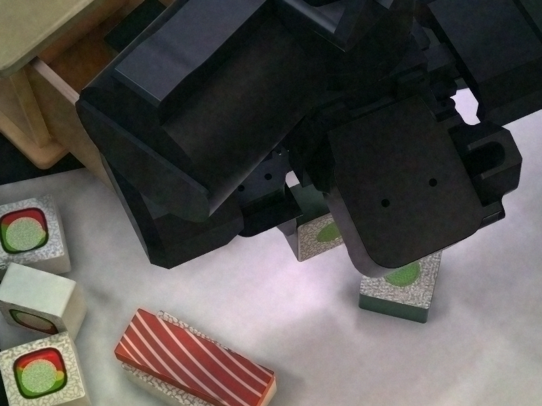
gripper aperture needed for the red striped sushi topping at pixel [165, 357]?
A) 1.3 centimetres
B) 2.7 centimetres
B)
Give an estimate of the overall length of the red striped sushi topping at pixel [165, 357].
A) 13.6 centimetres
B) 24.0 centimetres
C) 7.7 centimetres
C)
